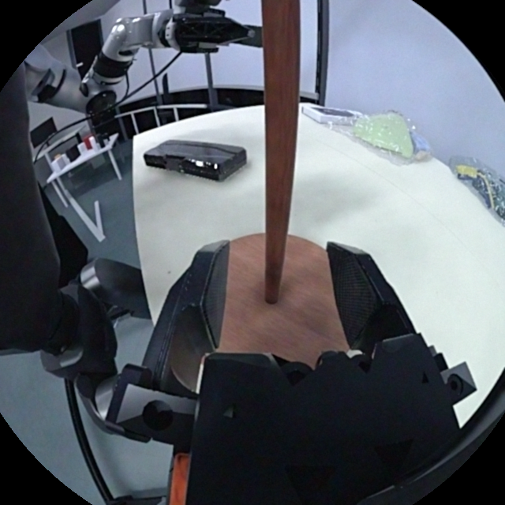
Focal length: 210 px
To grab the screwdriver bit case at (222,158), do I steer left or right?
left
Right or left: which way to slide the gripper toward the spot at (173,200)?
left
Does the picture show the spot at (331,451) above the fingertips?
no
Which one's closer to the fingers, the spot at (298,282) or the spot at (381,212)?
spot at (298,282)
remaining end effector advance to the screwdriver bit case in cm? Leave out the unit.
21
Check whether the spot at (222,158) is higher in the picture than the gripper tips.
yes
